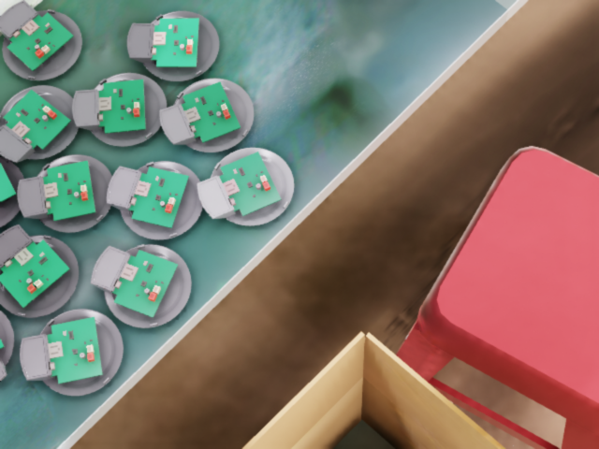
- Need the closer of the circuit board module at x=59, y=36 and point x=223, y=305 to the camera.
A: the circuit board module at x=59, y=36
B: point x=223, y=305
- A
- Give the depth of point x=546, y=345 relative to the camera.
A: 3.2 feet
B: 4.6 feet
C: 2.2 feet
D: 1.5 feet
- B
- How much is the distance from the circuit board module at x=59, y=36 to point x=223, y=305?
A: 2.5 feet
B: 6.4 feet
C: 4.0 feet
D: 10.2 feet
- A
